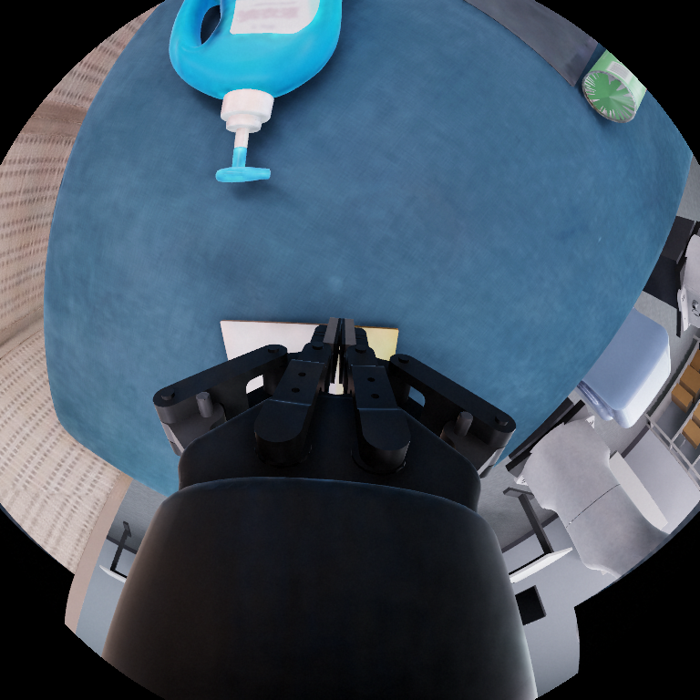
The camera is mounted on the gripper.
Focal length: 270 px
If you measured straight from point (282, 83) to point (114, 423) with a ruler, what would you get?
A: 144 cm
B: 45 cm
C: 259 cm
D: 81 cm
B: 45 cm

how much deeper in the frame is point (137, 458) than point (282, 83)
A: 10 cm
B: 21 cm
B: 21 cm

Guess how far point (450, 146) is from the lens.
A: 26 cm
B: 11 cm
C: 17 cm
C: 17 cm

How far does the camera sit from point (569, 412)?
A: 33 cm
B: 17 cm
A: 33 cm

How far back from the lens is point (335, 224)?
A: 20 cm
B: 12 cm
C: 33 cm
A: 20 cm

